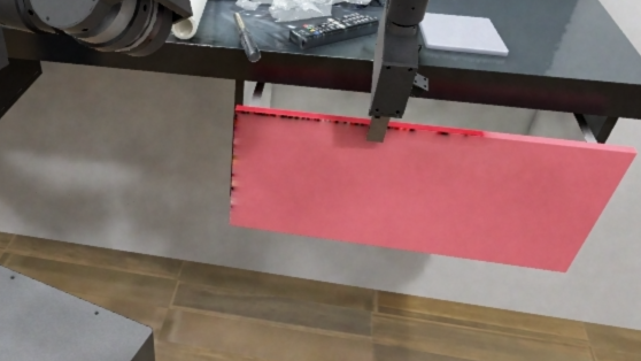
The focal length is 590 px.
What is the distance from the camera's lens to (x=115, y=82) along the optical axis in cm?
153.3

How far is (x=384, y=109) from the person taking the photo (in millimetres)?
850

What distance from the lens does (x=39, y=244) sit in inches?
72.53

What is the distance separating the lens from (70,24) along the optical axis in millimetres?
527

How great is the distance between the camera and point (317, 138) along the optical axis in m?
0.98

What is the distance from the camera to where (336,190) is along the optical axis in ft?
3.39

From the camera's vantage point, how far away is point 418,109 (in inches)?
52.43

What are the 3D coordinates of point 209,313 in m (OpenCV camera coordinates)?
(-0.339, 0.402, 1.715)

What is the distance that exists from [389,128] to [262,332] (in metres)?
0.93

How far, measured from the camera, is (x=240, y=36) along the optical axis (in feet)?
3.28

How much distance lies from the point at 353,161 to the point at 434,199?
0.494 feet

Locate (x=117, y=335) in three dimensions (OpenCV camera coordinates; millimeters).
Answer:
(-449, 341, 1211)
